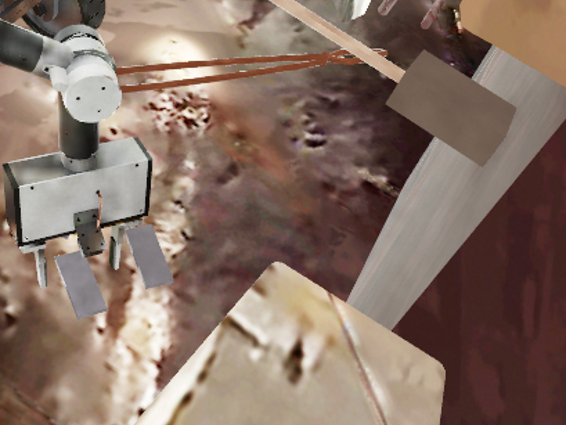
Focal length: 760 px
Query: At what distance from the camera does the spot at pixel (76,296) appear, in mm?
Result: 917 mm
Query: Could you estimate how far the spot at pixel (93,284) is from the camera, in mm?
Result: 934 mm
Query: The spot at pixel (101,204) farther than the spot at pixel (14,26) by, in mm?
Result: 175 mm
